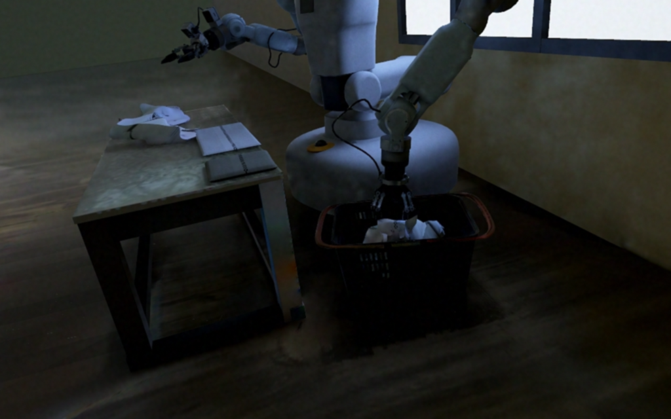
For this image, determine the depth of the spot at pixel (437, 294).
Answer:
3.7 ft
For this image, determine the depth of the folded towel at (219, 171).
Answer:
3.1 ft
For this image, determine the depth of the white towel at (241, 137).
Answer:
4.1 ft
